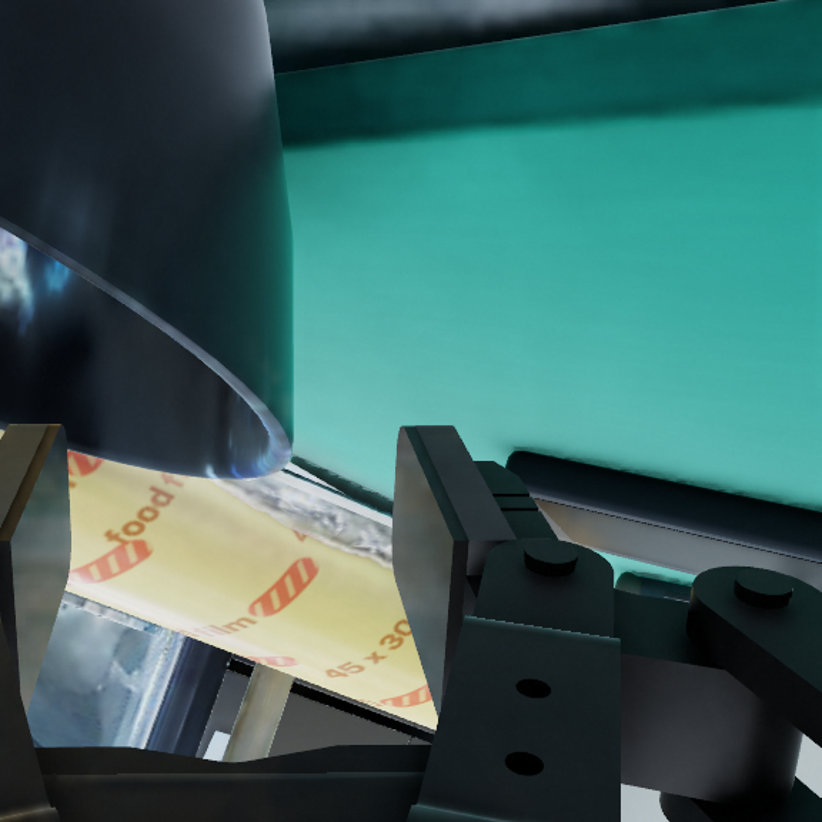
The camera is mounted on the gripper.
### Tell me whether point (200, 433) or point (341, 109) is closer to the end effector's fingertips. Format: JSON
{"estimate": "point (200, 433)"}

### Is the gripper lined up with point (551, 453) to within 4.6 centimetres? Format: JSON
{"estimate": false}

### fingertips to point (551, 453), forward component along the tool axis only? In cm, please. Format: JSON
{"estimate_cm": 17.8}

